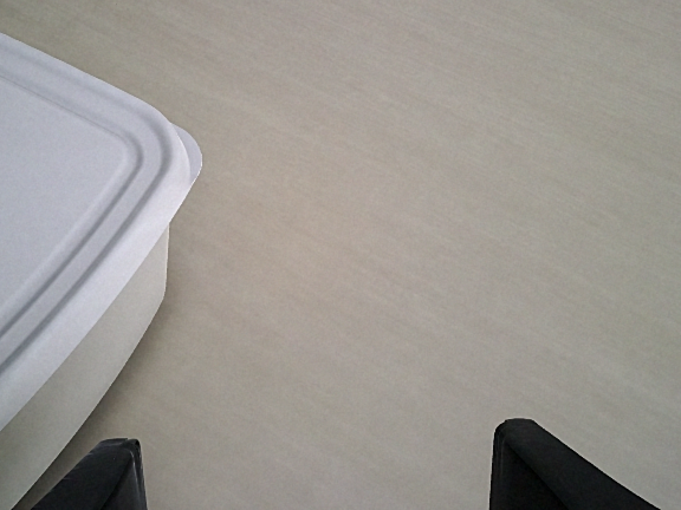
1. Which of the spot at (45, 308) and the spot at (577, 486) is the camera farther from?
the spot at (45, 308)
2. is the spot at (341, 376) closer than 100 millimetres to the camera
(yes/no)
no
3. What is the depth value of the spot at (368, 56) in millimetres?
~350 millimetres
